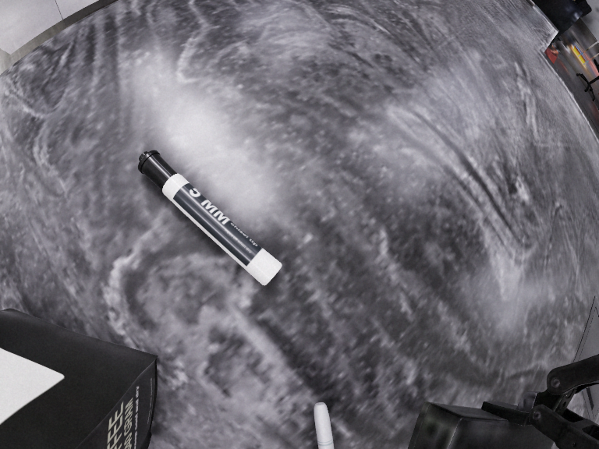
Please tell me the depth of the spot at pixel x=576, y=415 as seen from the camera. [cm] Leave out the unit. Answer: 8.3
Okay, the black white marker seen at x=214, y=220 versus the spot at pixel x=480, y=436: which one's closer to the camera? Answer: spot at pixel x=480, y=436
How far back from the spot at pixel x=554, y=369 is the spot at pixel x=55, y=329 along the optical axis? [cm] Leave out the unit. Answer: 3.4
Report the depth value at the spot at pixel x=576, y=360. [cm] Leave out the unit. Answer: 26.3
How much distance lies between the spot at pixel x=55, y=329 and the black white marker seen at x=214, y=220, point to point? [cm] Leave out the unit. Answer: 12.6
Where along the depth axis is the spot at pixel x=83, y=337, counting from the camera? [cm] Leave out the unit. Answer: 14.0
